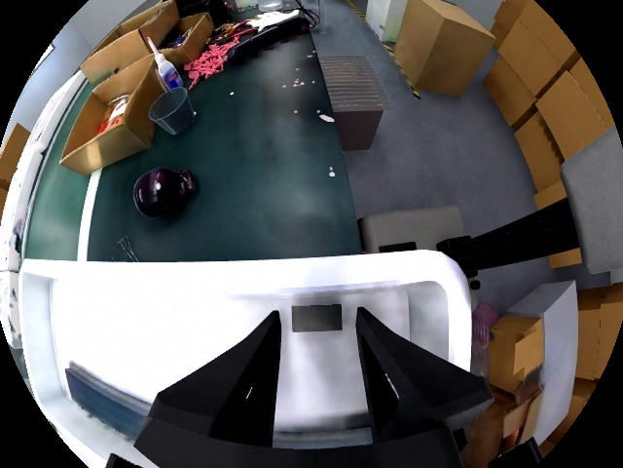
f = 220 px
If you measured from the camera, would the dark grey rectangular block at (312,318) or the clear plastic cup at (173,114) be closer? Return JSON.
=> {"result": "dark grey rectangular block"}
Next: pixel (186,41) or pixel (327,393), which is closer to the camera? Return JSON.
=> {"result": "pixel (327,393)"}
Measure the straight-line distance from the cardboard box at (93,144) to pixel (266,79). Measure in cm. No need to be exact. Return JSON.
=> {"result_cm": 29}
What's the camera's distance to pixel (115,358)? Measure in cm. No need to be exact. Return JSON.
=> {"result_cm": 11}
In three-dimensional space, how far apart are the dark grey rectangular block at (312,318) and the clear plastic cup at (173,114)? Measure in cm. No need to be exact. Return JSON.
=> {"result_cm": 29}
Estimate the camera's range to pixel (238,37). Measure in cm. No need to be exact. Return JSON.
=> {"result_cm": 32}
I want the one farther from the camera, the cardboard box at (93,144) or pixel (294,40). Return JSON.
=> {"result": "pixel (294,40)"}
